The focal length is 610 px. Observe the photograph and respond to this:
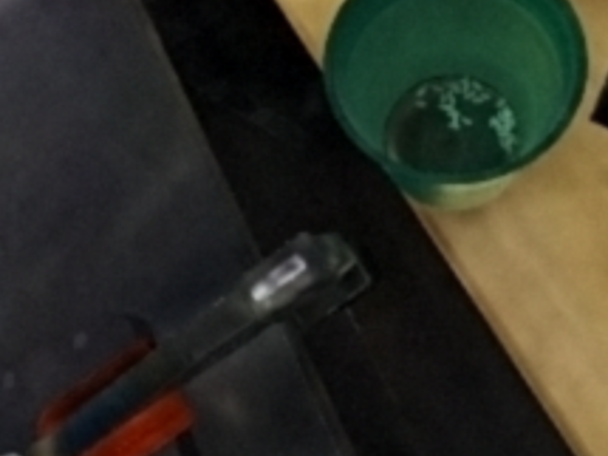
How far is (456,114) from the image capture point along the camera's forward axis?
9.46 inches

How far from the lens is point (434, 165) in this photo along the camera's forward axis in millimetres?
241

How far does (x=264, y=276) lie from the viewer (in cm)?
17.3

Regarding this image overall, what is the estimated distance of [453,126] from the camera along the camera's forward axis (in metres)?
0.24

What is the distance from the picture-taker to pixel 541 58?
0.18 meters

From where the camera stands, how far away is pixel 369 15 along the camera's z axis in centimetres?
18.6

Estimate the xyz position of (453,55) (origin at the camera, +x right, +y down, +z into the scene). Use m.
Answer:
(0.062, -0.070, 0.226)

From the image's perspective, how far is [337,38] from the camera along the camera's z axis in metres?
0.18

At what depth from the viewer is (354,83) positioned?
196 mm

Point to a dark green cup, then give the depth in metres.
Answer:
[425,58], 0.227 metres

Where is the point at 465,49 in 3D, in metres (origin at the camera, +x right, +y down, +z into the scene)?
(0.065, -0.071, 0.220)
